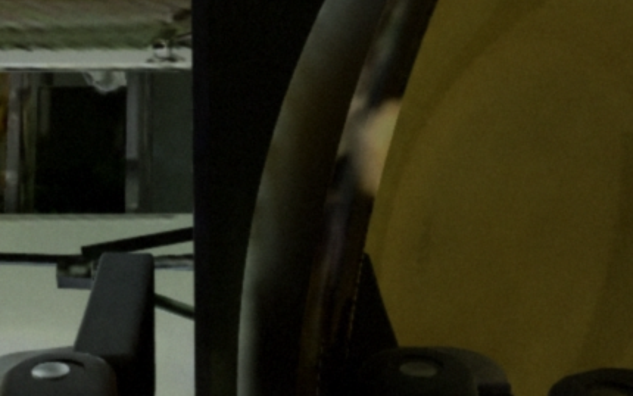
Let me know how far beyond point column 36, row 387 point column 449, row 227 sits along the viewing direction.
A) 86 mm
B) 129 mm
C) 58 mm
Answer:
A
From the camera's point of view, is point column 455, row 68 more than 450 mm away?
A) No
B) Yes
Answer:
A
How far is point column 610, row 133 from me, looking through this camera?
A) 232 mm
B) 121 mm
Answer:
A
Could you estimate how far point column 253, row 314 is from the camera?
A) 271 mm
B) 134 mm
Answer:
B
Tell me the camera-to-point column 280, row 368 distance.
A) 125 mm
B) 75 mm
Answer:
A
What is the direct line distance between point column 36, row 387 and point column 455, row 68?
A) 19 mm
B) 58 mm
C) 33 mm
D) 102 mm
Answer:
D
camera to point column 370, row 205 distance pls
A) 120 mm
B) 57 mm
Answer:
A
